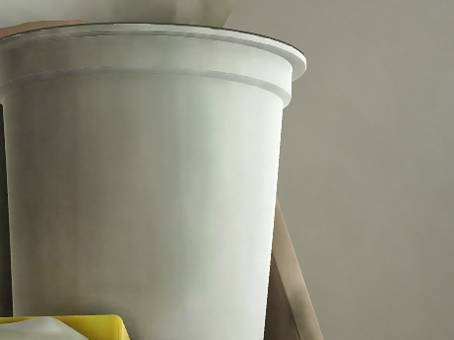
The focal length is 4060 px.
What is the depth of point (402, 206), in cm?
71.7
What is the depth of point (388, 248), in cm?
71.0
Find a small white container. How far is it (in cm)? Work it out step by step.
Position in the image: (197, 125)
Edges: (6, 170), (274, 211)
Apparent size = sqrt((274 - 6)^2 + (211 - 170)^2) = 271 px
Real size ≈ 4.0 cm
Distance from the camera = focal length * real size / apparent size = 4060 * 4.0 / 271 = 59.9 cm
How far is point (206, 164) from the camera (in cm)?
59.6
